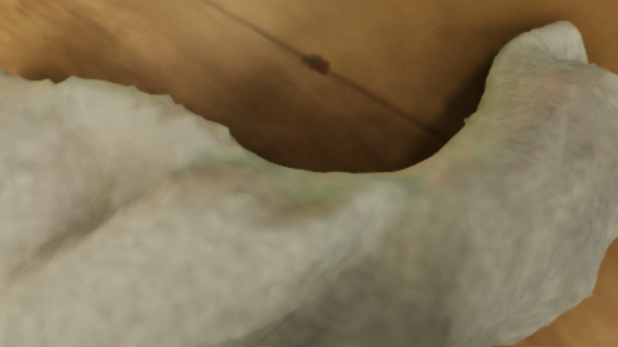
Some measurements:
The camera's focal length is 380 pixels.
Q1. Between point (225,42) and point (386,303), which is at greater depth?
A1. point (225,42)

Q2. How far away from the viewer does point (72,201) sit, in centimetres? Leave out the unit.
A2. 6.4

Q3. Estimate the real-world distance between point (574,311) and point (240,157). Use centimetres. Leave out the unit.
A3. 13.8

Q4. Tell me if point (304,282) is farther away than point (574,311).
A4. No

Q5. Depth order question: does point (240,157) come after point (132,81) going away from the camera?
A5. No

